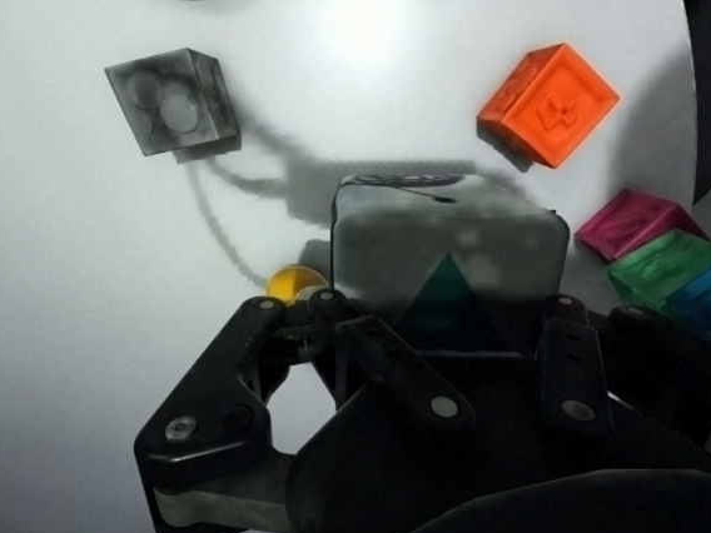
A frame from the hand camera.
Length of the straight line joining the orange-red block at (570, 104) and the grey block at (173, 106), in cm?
25.4 cm or so.

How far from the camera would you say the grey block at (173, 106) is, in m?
It's roughly 0.224 m from the lens.

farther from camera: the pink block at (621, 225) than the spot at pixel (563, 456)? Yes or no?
yes

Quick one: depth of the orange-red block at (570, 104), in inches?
Approximately 8.9 in.

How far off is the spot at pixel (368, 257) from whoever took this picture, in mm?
113 mm or so.

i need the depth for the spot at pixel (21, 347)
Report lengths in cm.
That's 37.1 cm.

